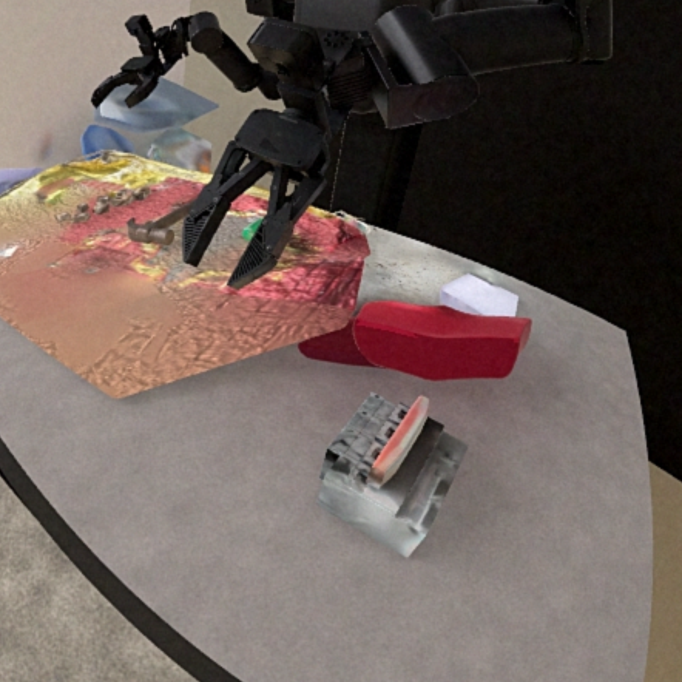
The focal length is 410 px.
When the red angular block at (418, 354) and the grey blocky component at (378, 485) are compared by distance to the camera, the closer is the grey blocky component.
From where the picture was taken, pixel (372, 360) is about 42.3 cm away.
From the viewpoint of this photo, pixel (102, 318) is 45.5 cm away.
As the crow flies, the red angular block at (418, 354) to the grey blocky component at (378, 485) is 16.5 cm.
